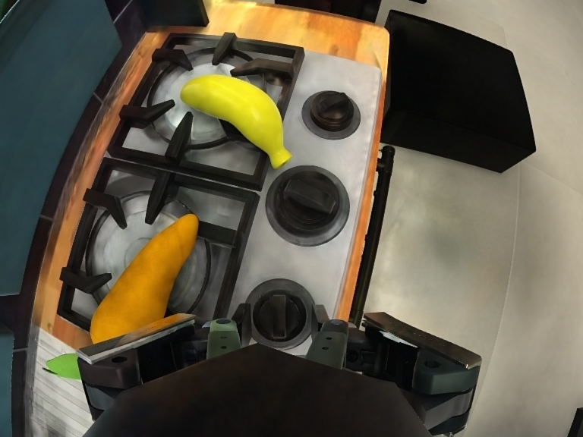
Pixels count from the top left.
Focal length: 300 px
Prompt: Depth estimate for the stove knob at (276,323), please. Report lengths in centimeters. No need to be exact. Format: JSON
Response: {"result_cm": 18}

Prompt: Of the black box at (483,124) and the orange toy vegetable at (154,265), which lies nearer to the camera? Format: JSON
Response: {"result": "orange toy vegetable"}

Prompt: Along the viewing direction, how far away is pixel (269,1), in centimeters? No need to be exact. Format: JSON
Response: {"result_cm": 102}

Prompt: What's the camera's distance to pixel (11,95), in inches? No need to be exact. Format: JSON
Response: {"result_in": 5}

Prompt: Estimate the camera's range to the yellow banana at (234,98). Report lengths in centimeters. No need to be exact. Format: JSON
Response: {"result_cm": 18}

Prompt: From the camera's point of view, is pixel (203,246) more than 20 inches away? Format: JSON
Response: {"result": false}

